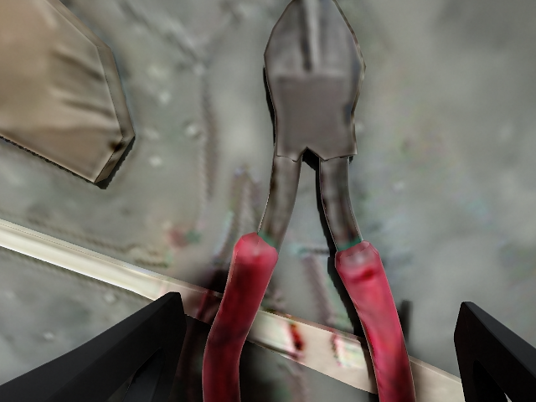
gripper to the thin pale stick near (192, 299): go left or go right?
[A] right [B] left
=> [B]
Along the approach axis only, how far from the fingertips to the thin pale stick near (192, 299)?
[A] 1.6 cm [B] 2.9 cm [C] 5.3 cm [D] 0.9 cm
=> [B]
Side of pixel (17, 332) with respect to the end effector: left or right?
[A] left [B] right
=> [A]
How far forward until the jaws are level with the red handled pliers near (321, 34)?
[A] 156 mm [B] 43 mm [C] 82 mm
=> [B]
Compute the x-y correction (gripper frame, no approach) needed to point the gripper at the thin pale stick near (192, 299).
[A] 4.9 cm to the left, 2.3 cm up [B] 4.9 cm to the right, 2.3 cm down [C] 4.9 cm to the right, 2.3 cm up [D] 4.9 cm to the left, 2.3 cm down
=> [D]
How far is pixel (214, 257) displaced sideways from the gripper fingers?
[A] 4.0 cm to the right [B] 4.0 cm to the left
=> [B]
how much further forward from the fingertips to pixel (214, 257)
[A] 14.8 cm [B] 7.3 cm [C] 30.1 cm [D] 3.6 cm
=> [D]
